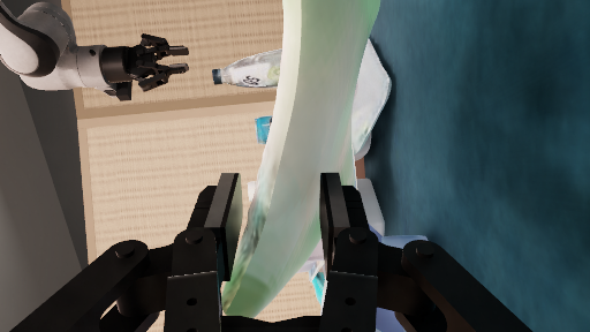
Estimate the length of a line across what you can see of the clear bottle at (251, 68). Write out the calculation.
Physical size ≈ 5.4 cm
Opposite edges: (251, 56), (251, 87)
Size in the image = 87 - 56 = 31 px
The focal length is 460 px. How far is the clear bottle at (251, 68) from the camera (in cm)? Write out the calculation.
Distance from the camera = focal length * physical size / size in the image = 460 * 5.4 / 31 = 80.1 cm
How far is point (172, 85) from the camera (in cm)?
198.6
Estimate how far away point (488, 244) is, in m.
0.272
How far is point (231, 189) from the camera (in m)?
0.160
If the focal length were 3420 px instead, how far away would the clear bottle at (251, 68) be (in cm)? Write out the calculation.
Distance from the camera = focal length * physical size / size in the image = 3420 * 5.4 / 31 = 595.7 cm
